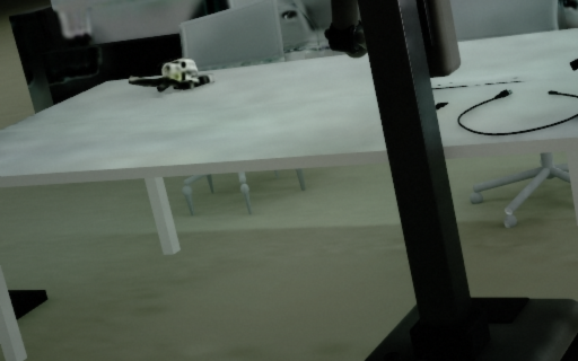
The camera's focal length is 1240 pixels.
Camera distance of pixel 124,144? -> 3.73m
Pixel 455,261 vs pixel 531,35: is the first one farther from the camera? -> No
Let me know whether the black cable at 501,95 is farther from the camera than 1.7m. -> Yes
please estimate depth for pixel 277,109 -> 3.76m
